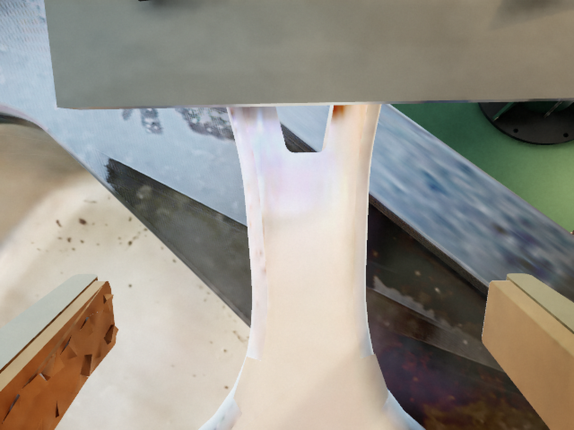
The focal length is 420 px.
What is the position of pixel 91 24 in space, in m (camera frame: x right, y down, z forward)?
(-0.008, -0.008, 0.017)

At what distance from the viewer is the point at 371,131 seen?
0.295 ft

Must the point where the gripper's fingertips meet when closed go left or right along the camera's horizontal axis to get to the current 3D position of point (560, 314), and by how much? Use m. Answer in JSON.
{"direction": "right", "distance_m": 0.036}

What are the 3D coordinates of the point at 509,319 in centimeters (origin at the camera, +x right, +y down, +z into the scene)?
(3.5, 1.6, 6.6)

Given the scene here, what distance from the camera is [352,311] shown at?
0.088 metres

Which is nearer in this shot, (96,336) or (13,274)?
(96,336)

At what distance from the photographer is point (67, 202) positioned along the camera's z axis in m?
0.393

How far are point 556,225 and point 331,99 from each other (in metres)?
0.182

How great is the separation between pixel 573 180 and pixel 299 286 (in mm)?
881

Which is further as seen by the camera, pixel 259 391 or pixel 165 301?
pixel 165 301

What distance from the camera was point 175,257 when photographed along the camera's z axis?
37.9cm

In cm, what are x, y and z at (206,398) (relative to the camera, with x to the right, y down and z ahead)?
(-6.9, 15.8, 36.5)

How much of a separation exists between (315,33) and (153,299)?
15.37 inches

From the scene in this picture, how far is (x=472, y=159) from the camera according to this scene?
82.6 cm

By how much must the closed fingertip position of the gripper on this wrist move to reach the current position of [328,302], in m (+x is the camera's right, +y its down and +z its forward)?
(0.006, 0.001, 0.014)

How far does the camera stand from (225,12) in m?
0.017

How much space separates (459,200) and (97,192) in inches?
12.90

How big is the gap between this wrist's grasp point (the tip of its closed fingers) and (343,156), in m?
0.033

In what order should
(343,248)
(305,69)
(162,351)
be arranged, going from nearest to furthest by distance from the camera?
1. (305,69)
2. (343,248)
3. (162,351)

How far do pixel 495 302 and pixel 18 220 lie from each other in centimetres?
41.6

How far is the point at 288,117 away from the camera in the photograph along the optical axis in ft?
0.638

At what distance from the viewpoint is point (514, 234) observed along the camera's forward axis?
6.67 inches

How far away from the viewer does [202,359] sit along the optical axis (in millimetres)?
368

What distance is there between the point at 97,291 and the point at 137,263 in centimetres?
33.4

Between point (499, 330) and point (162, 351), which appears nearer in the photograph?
point (499, 330)

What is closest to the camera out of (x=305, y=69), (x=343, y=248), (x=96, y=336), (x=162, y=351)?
(x=305, y=69)

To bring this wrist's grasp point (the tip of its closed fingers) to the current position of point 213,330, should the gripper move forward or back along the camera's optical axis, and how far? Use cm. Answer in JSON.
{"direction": "forward", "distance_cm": 29.5}
